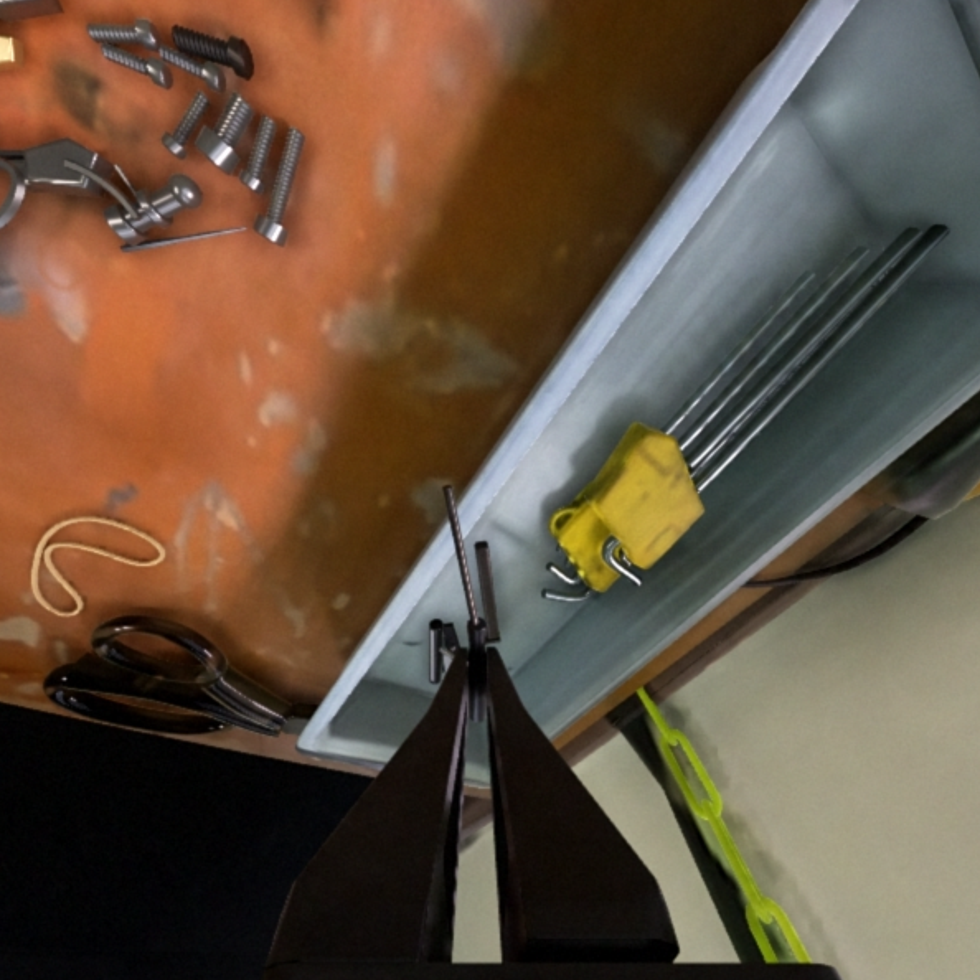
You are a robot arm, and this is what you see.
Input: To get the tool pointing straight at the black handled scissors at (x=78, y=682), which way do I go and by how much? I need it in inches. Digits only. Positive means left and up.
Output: (7.9, -2.4)
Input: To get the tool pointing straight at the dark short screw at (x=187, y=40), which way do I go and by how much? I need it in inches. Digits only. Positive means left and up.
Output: (2.8, 6.4)
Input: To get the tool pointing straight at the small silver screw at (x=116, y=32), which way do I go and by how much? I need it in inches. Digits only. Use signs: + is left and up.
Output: (3.5, 6.4)
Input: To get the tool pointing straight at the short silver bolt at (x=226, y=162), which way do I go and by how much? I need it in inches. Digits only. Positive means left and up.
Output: (2.7, 5.5)
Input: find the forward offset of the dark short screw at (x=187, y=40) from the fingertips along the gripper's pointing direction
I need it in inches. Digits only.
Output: 1.8
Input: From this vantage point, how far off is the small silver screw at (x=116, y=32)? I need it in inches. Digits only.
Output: 3.6
